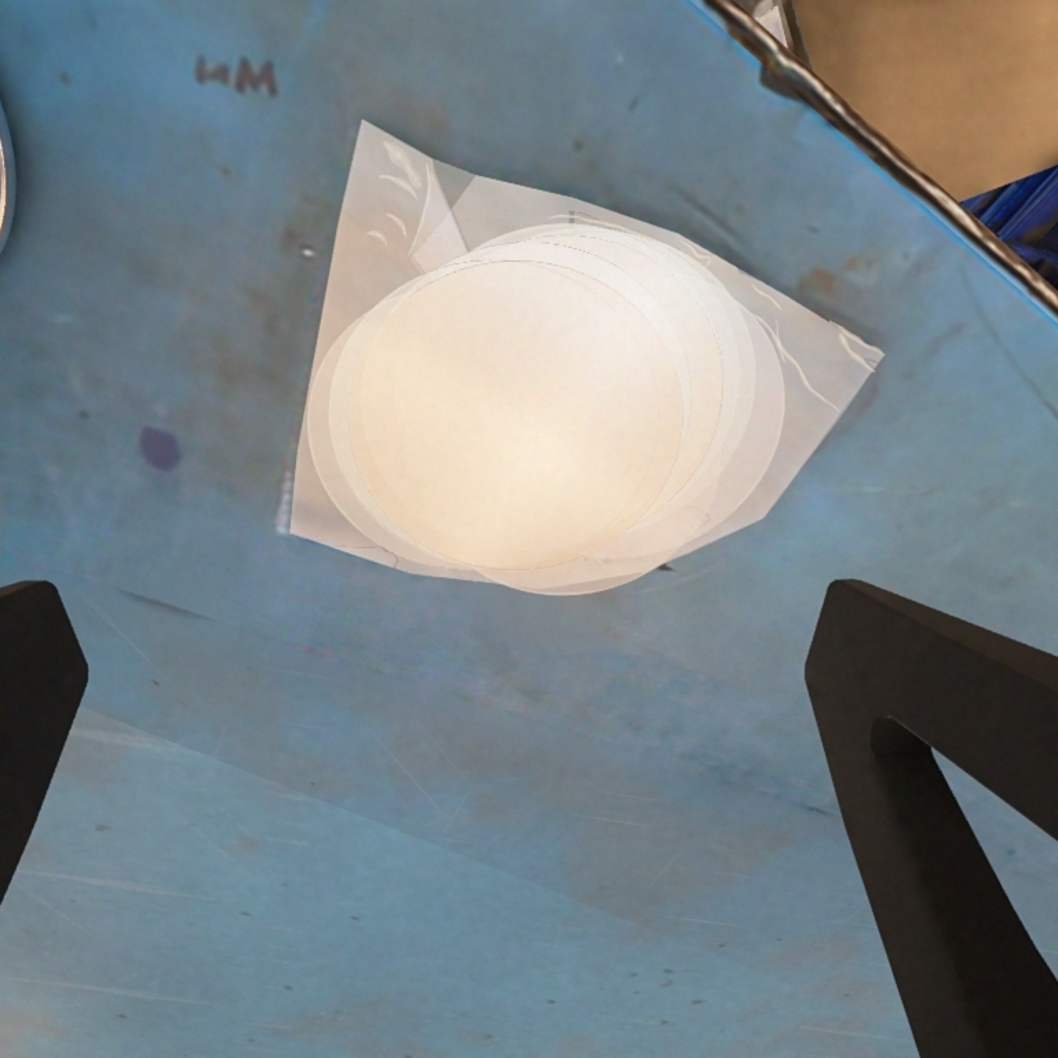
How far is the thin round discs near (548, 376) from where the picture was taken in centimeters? 14
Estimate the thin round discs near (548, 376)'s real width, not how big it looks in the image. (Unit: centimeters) 7
